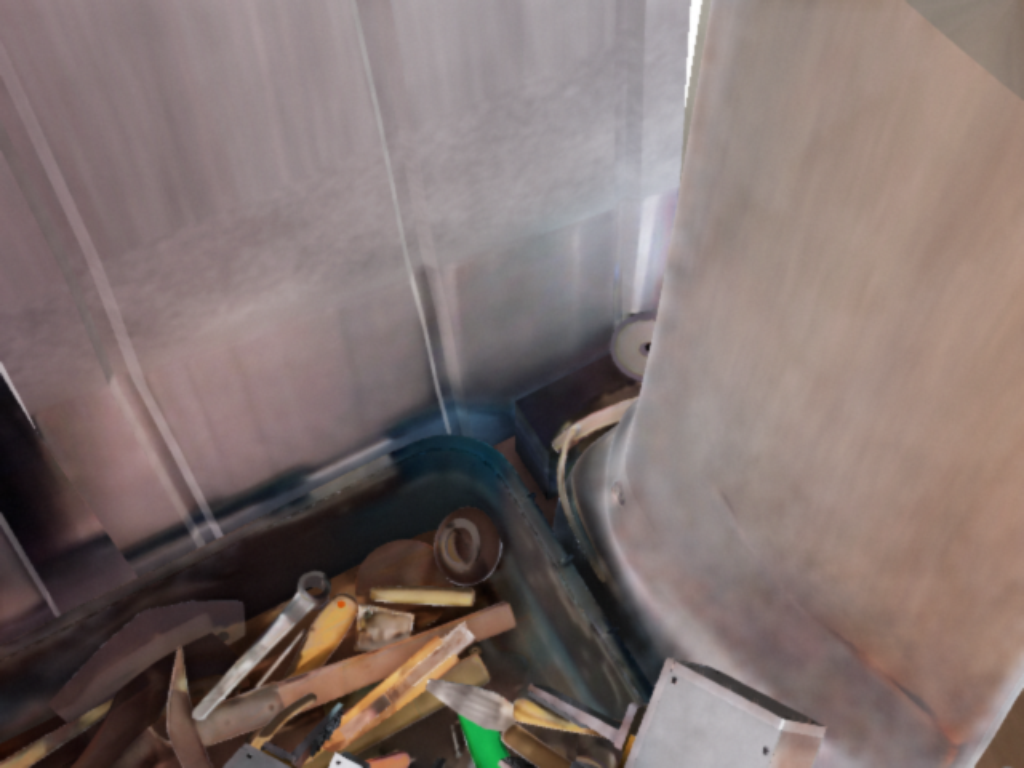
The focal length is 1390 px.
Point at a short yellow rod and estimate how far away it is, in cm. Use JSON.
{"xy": [410, 596], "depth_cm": 123.8}
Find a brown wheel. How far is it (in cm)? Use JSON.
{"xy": [456, 540], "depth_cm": 125.1}
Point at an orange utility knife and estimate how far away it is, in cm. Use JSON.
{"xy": [394, 693], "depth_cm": 118.1}
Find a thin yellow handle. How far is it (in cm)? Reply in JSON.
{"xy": [28, 756], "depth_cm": 117.7}
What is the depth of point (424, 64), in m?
0.874
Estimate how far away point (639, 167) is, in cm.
109.7
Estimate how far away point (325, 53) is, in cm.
82.1
